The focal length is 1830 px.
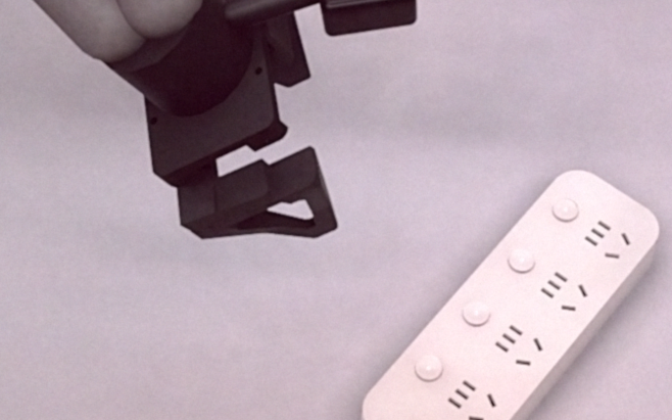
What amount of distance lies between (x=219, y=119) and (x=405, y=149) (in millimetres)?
268

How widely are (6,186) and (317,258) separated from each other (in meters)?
0.18

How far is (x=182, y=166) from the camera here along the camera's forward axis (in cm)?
82.1

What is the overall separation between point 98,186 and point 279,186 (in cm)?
25.7

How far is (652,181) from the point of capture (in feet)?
3.48

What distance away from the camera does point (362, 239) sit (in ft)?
3.41

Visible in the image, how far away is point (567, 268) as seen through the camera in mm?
995

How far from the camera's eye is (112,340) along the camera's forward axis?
100.5 centimetres

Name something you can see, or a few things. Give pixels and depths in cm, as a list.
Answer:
- white power strip [500,331]: 97.5 cm

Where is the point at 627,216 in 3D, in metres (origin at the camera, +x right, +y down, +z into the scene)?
(0.162, 0.003, 1.013)

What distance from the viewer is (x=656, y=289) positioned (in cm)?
102.4

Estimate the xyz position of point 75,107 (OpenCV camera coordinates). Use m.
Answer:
(-0.154, -0.060, 1.086)

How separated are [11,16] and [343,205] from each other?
243mm

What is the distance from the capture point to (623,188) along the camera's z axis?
105.9cm

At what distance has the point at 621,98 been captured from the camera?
1093 mm
